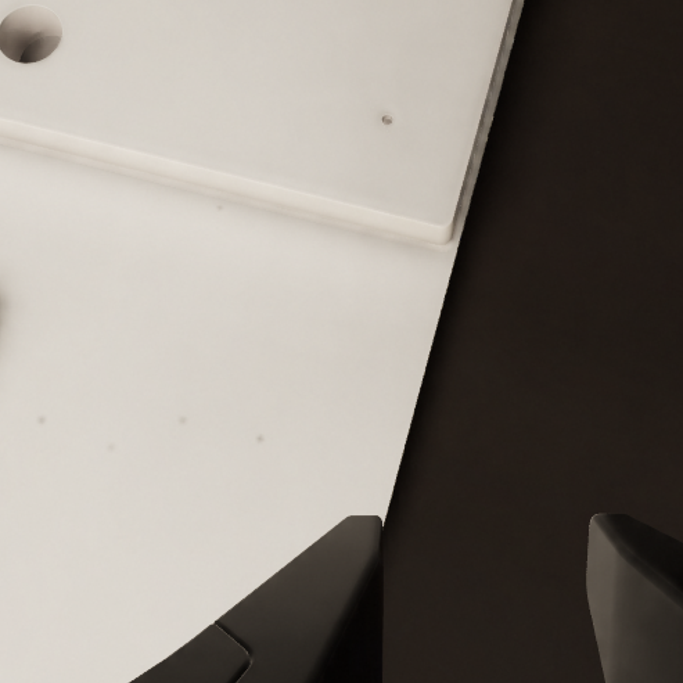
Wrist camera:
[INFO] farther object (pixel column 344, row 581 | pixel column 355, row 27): pixel column 355, row 27
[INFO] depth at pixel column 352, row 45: 242mm
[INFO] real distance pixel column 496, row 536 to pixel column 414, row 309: 60mm
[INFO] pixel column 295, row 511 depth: 227mm
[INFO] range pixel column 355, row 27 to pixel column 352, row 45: 5mm
